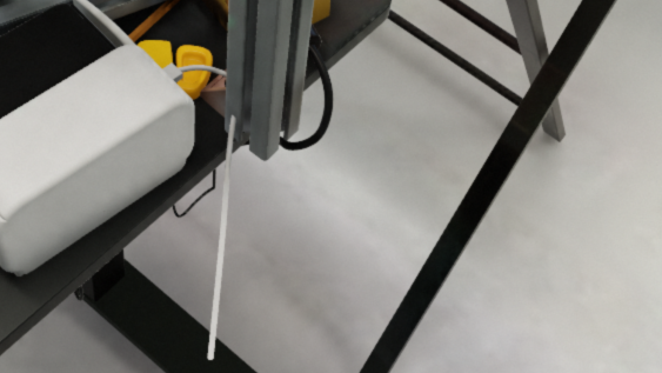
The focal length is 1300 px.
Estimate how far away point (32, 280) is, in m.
0.836
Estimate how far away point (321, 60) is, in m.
0.939
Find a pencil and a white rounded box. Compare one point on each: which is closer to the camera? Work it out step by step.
Pencil: at (134, 34), depth: about 94.4 cm
White rounded box: at (80, 113), depth: about 81.2 cm
Compare the depths: 81.2 < 94.4
Closer: white rounded box
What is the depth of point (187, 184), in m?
0.893
